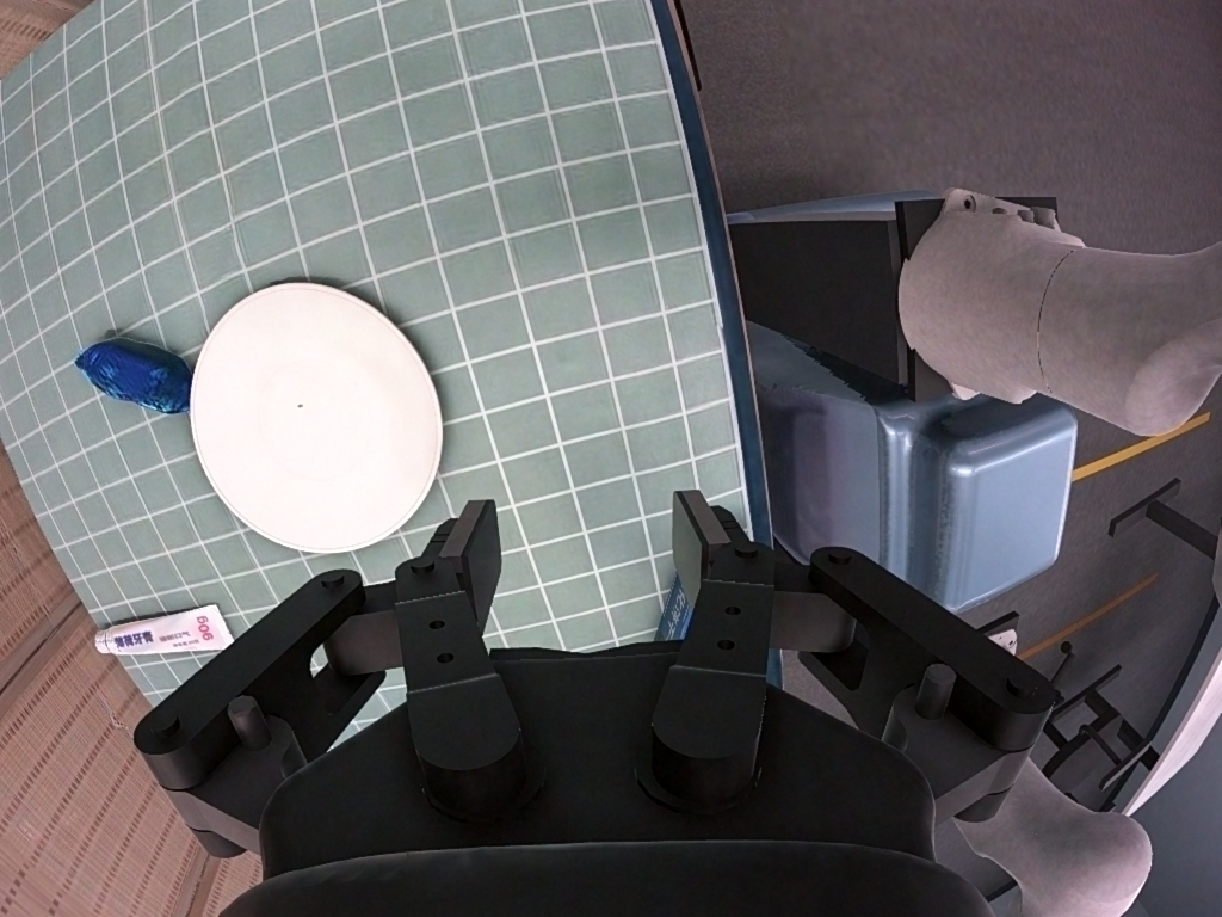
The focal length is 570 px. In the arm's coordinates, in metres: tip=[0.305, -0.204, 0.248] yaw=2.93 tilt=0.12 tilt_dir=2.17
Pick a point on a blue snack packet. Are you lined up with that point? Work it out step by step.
Blue snack packet: at (131, 375)
Spot straight below the gripper: (548, 352)
Offset right in the image ~ -0.317 m
Offset up in the image ~ 0.025 m (as if seen from straight overhead; perspective puts the point's pixel below the landing spot)
Image right, in the arm's axes = (cos(yaw), sin(yaw)) = (cos(2.93), sin(2.93)) = (-0.978, 0.210)
Image up, in the arm's axes = (-sin(yaw), cos(yaw)) = (-0.210, -0.978)
Move = offset right * image right + offset up * image up = -0.317 * (-0.978, 0.210) + 0.025 * (-0.210, -0.978) = (0.305, -0.091) m
Goal = tip + move = (0.305, -0.204) + (0.305, -0.091) = (0.610, -0.295) m
Length of the move = sqrt(0.305**2 + (-0.091)**2) = 0.318 m
Lined up (within 0.02 m)? 0.318 >= 0.02, so no
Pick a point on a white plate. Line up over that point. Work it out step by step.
White plate: at (308, 467)
Spot straight below the gripper: (548, 352)
Offset right in the image ~ -0.192 m
Offset up in the image ~ -0.072 m
Image right, in the arm's axes = (cos(yaw), sin(yaw)) = (cos(2.93), sin(2.93)) = (-0.978, 0.210)
Image up, in the arm's axes = (-sin(yaw), cos(yaw)) = (-0.210, -0.978)
Move = offset right * image right + offset up * image up = -0.192 * (-0.978, 0.210) + (-0.072) * (-0.210, -0.978) = (0.203, 0.030) m
Goal = tip + move = (0.305, -0.204) + (0.203, 0.030) = (0.508, -0.174) m
Length of the move = sqrt(0.203**2 + 0.030**2) = 0.205 m
Lined up to begin with (within 0.02 m)? 0.205 >= 0.02, so no
